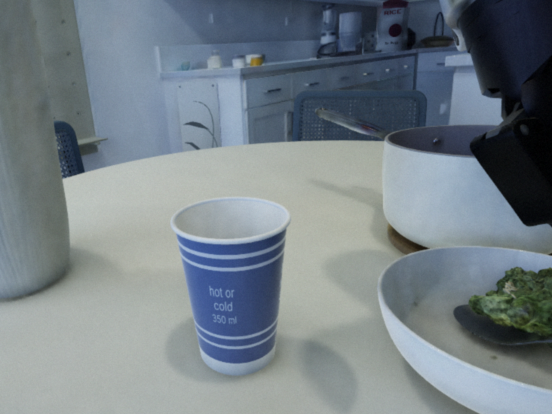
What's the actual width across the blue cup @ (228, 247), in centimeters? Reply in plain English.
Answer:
About 6.9 cm across.
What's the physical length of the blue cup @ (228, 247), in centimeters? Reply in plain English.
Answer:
It's 13.3 cm long.
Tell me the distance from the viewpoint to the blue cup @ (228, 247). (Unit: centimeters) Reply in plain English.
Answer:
Close to 26.8 cm.
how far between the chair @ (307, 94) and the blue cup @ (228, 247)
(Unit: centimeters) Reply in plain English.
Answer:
I'd say 141.0 cm.
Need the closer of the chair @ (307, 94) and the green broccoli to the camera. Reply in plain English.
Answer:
The green broccoli, by the look of it.
